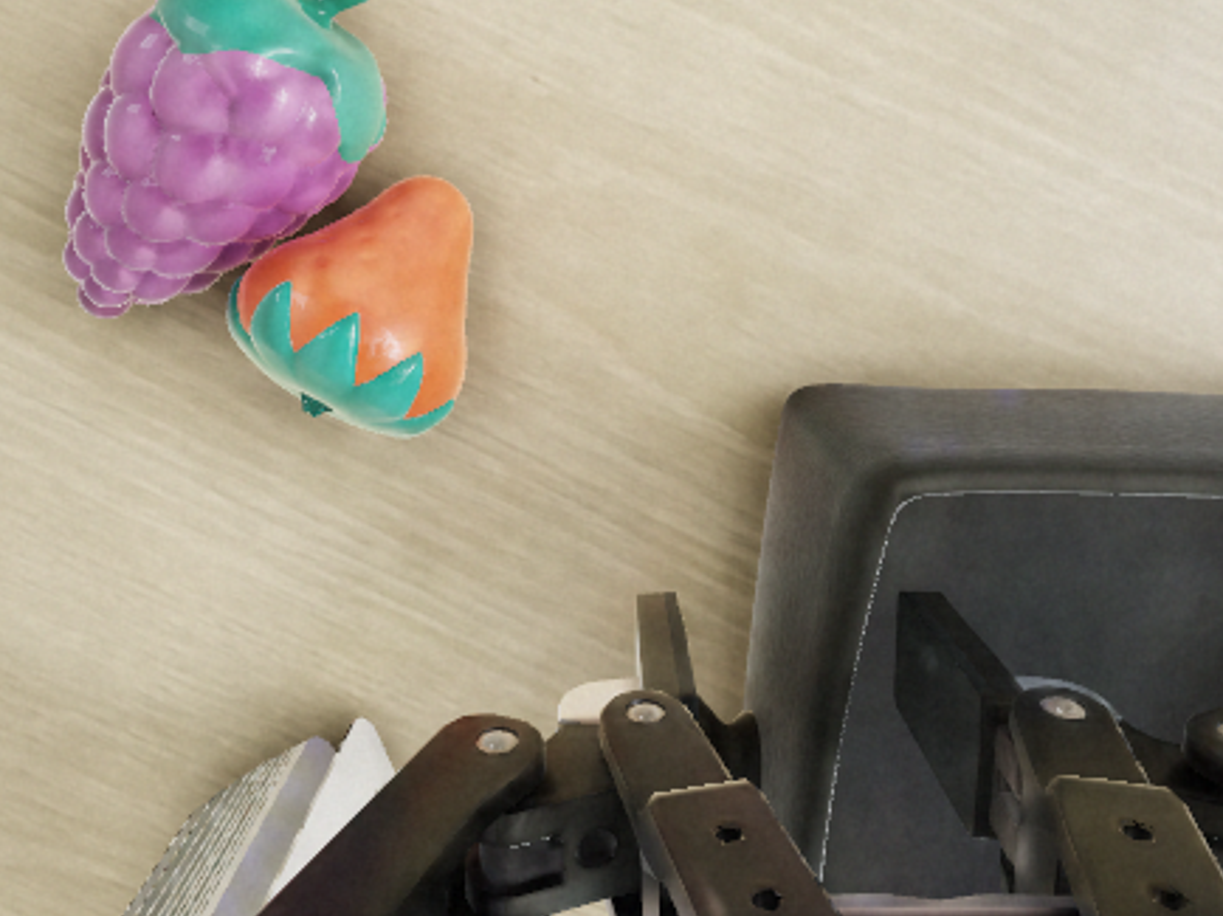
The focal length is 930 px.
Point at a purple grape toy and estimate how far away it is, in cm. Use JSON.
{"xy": [246, 116], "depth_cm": 15.1}
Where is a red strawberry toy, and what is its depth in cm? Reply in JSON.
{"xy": [387, 288], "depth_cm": 16.2}
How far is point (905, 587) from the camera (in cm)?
20.1
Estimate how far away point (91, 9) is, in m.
0.190
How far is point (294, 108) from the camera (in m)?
0.152
